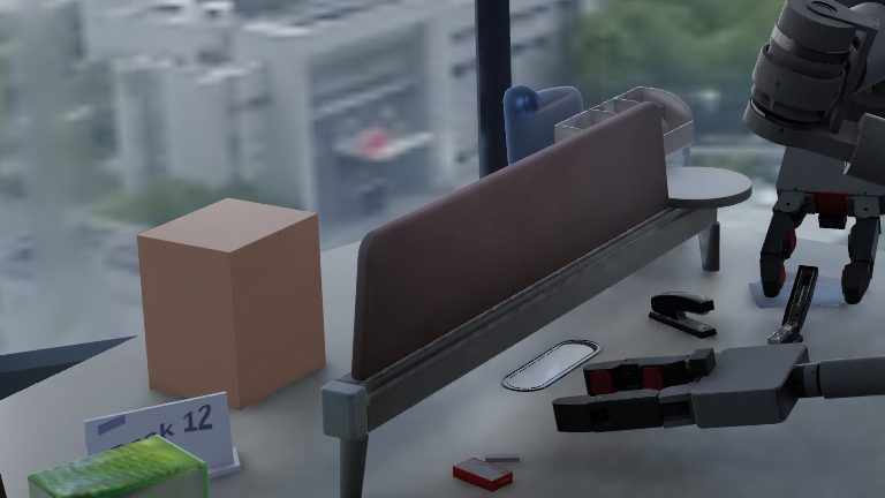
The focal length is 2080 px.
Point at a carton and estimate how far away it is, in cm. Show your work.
Position in the image: (237, 324)
Edges: (143, 309), (322, 299)
Size in the image = sqrt((322 - 143)^2 + (309 - 299)^2) = 179 px
Real size: about 25.7 cm
Depth = focal length * real size / size in the image = 2080 * 25.7 / 179 = 298.6 cm
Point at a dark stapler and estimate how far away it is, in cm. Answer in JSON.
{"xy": [799, 289], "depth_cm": 309.3}
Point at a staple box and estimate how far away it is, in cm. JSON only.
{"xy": [492, 476], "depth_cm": 260.4}
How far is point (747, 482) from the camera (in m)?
2.599
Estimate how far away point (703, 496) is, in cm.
256.5
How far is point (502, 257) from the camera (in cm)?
281.0
